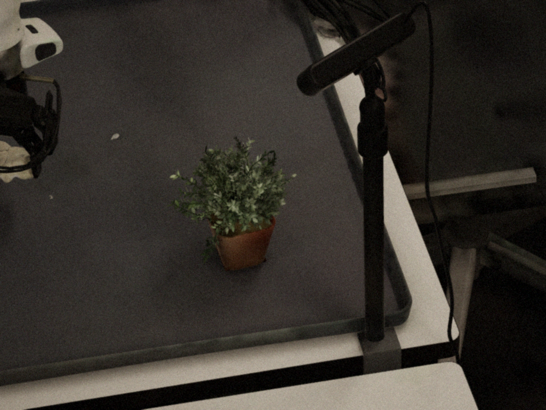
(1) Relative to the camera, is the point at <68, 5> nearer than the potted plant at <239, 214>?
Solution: No
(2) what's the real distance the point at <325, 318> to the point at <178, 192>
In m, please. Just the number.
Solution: 0.3
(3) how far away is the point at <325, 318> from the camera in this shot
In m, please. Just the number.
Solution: 2.8
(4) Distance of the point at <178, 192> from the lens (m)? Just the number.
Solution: 3.0
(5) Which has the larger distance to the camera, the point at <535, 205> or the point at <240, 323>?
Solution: point at <535, 205>
